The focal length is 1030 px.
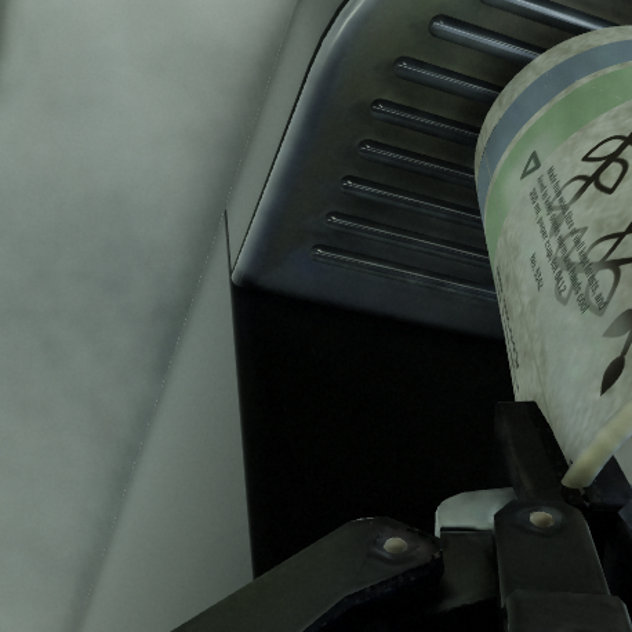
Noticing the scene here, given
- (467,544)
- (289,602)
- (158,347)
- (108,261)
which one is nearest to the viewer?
(289,602)

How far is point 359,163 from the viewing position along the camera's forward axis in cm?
24.5

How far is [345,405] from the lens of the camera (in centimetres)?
24.2

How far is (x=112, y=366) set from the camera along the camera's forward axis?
0.33m

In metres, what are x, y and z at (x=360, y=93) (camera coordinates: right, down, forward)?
(0.010, -0.050, 0.233)

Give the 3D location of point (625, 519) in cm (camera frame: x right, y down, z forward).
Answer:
(3.8, 2.5, 12.3)

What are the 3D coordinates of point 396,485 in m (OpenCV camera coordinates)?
(0.018, 0.037, 0.226)

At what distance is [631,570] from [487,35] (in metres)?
0.14

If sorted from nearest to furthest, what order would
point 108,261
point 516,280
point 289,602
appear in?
point 289,602 < point 516,280 < point 108,261

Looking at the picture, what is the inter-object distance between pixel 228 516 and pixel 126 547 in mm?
127

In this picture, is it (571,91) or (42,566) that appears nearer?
(571,91)

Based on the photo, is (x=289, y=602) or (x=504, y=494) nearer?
(x=289, y=602)

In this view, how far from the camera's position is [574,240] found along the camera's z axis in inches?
6.61

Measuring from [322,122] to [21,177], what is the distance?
96 millimetres

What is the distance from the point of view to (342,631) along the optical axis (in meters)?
0.11

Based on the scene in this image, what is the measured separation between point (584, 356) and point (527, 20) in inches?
4.14

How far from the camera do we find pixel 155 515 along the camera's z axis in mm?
300

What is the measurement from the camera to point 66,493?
364mm

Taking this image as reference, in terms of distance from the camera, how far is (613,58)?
0.20 metres

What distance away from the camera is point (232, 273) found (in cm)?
26.5

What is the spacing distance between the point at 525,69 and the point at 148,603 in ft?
0.57

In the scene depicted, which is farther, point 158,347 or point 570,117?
point 158,347

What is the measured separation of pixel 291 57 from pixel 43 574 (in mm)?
234
